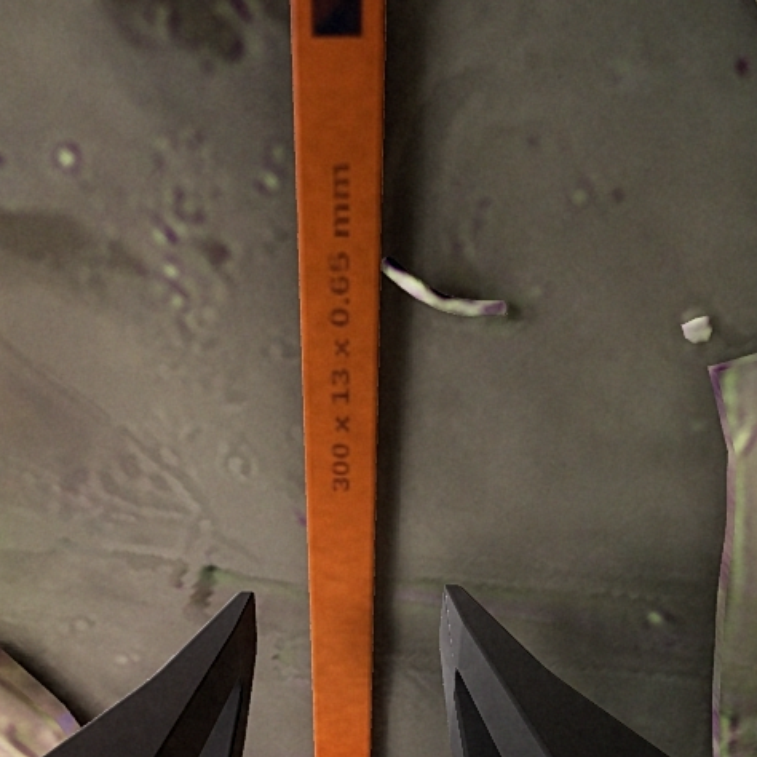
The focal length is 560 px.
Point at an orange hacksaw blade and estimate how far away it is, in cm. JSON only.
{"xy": [350, 88], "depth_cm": 9.0}
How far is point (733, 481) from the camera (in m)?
0.118
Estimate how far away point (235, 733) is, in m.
0.092
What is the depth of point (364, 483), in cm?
11.7
